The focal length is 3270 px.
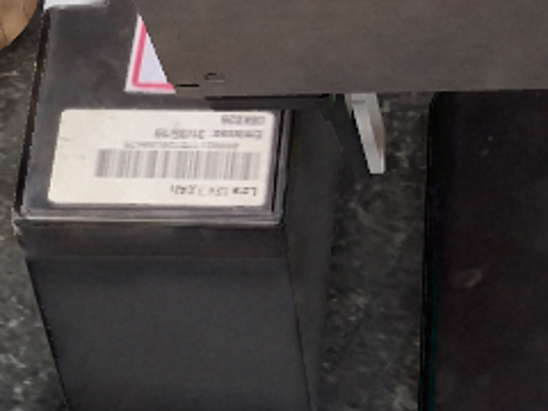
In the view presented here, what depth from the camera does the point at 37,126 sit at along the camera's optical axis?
31.07 inches

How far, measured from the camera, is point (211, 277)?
31.01 inches

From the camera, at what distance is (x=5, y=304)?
34.59 inches

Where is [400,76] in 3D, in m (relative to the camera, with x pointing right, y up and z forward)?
(0.025, 0.025, 0.634)

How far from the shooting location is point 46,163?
78.2 cm

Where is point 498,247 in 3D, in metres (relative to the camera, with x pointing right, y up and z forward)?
(0.059, -0.011, 0.864)

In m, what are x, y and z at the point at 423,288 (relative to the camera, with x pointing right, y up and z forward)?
(0.039, -0.022, 0.861)

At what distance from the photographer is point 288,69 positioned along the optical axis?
63.2 cm

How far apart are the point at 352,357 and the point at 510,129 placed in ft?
0.262

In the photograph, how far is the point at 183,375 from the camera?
0.825 m

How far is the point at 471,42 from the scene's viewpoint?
61.7 cm

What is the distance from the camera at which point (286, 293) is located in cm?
79.1

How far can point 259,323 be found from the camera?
0.802m
